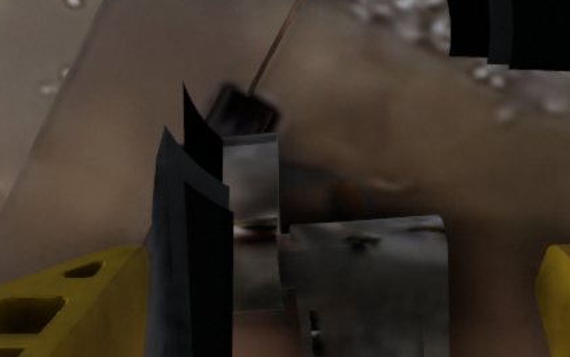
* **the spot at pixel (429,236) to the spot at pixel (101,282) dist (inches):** 2.4
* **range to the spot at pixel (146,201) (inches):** 4.7
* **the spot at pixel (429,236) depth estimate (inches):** 4.2
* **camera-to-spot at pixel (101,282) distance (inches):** 3.6
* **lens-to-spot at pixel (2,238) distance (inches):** 4.8
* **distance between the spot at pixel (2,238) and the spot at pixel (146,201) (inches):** 1.2
